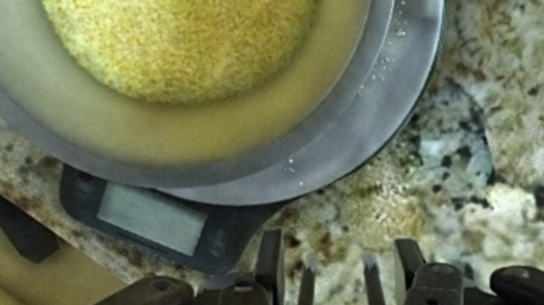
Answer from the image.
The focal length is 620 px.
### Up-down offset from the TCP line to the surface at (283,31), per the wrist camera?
up: 7.7 centimeters

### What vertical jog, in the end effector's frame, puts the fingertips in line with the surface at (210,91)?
up: 5.6 centimeters

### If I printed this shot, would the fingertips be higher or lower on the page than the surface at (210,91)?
lower

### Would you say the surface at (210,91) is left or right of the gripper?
left

